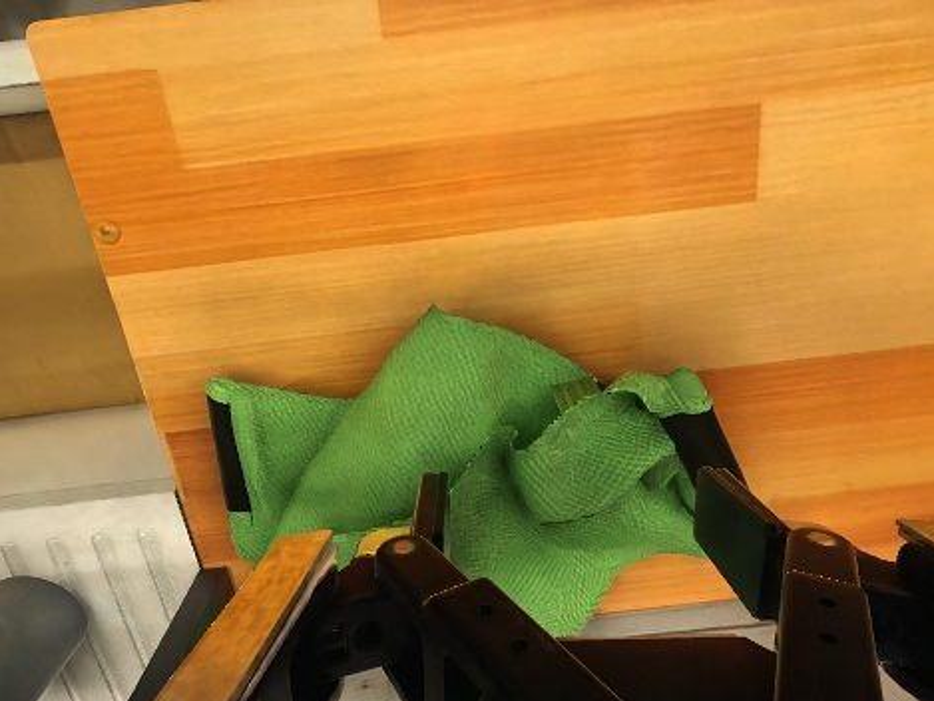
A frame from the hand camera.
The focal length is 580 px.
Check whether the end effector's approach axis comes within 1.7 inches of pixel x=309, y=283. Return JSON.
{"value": false}
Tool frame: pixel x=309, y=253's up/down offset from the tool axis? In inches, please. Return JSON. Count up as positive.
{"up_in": 2.6}
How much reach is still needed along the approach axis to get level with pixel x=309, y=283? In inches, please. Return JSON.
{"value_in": 1.8}
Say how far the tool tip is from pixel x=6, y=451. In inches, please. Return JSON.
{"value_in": 11.2}
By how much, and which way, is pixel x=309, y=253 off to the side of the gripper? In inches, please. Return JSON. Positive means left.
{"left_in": 3.2}
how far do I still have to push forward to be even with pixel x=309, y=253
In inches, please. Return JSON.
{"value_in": 1.8}
